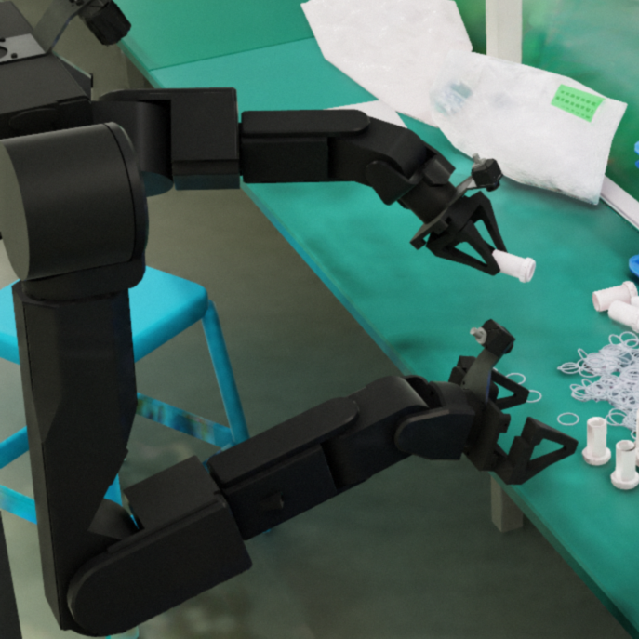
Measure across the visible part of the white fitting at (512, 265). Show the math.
Real size ≈ 4.7 cm
Opposite edges: (496, 262), (533, 271)
Apparent size = √((533 − 496)² + (271 − 262)²) = 38 px
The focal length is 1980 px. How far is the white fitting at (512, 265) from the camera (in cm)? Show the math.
Depth = focal length × real size ÷ apparent size = 1980 × 4.7 ÷ 38 = 244.9 cm
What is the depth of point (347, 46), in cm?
305.4
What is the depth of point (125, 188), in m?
1.643
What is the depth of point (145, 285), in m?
3.085
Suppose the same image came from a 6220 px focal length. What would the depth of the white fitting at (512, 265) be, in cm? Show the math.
Depth = focal length × real size ÷ apparent size = 6220 × 4.7 ÷ 38 = 769.3 cm
